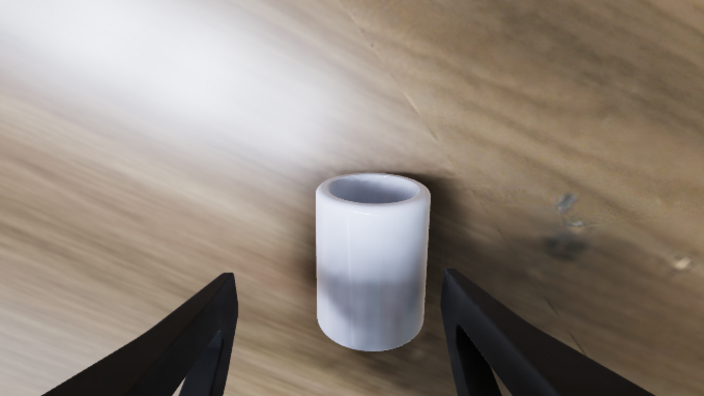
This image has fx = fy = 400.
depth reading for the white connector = 10.4 centimetres
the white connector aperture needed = 3.1 centimetres
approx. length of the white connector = 5.2 centimetres
